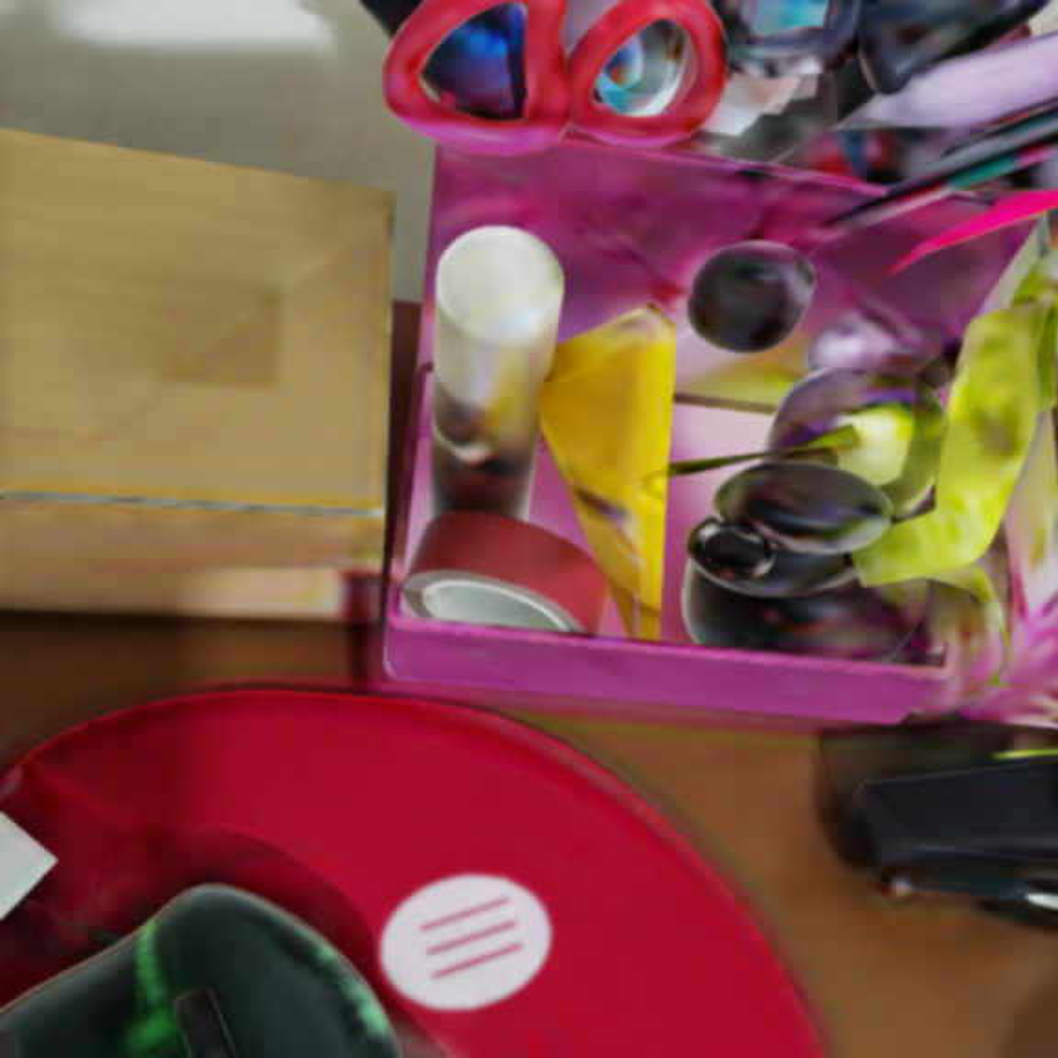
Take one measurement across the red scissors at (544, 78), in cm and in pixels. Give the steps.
True span: about 5.1 cm
Edges: (382, 78), (726, 78)
Span in pixels = 726 - 382 = 344 px
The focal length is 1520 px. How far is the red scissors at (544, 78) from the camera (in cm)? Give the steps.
Depth = focal length * true span / span in pixels = 1520 * 5.1 / 344 = 22.5 cm
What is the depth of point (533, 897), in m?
0.29
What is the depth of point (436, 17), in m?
0.21
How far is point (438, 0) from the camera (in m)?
0.21
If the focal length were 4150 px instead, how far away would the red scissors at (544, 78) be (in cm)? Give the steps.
Depth = focal length * true span / span in pixels = 4150 * 5.1 / 344 = 61.5 cm
